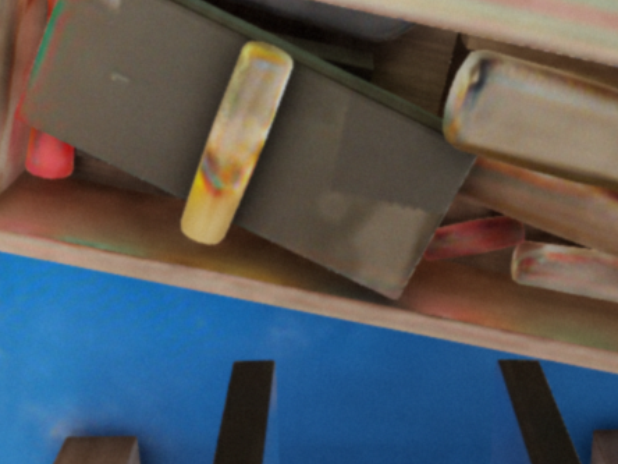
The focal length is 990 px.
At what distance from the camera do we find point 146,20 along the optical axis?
33.0cm

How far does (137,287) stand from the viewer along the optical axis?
1.465 ft

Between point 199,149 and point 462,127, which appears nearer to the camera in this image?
point 462,127

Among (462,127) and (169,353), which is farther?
(169,353)

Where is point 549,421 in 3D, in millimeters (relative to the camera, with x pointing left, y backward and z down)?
(-34, -141, 27)

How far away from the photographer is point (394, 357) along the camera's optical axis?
453mm

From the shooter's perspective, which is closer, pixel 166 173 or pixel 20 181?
pixel 166 173

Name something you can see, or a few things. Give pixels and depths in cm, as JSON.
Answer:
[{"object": "yellow rounded bar", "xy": [263, 91], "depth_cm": 31.7}]

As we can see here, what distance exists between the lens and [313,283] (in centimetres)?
36.1

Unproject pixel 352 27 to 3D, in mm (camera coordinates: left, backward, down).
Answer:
(-16, -362, -75)

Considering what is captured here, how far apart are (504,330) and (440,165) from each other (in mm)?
68

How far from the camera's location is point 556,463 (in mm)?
132

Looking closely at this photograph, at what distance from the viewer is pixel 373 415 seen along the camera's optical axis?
0.465 meters

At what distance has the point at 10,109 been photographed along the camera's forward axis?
369mm

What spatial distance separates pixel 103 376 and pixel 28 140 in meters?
0.123

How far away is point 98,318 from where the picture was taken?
0.453 m

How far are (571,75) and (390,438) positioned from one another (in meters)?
0.218

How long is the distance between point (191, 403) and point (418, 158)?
0.192 m
